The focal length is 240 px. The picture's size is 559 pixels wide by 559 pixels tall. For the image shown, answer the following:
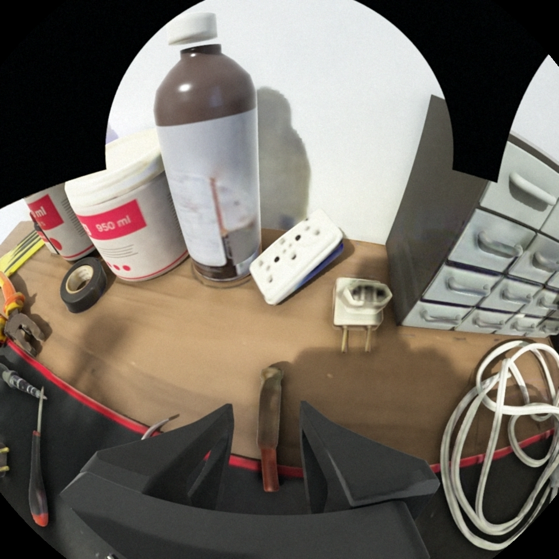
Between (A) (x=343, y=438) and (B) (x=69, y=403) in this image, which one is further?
(B) (x=69, y=403)

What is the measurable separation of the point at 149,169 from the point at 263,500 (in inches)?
8.86

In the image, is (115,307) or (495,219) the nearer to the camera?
(495,219)

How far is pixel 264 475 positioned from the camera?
0.342ft

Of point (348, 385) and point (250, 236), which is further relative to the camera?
point (250, 236)

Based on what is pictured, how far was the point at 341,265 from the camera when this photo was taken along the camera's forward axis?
0.710 ft

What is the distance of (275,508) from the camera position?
0.313ft

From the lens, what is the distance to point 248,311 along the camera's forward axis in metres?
0.19

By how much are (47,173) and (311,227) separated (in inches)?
7.00

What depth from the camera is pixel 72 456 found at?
0.10 metres

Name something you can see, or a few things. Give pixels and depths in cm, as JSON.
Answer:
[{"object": "white plug adapter", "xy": [364, 295], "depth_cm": 15.5}, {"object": "bottle", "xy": [189, 109], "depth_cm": 9.5}, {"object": "white multi-socket outlet", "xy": [275, 282], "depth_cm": 17.6}, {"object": "coiled white cable", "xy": [448, 482], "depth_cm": 8.9}]

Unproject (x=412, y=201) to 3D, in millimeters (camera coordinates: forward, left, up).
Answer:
(166, -106, 62)

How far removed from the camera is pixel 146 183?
0.475 ft

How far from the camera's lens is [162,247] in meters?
0.19

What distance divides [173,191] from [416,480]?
17.5 cm

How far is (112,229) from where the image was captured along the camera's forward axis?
150 millimetres

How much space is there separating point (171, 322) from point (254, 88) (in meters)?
0.18

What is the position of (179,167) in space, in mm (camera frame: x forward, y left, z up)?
(122, 58, 65)
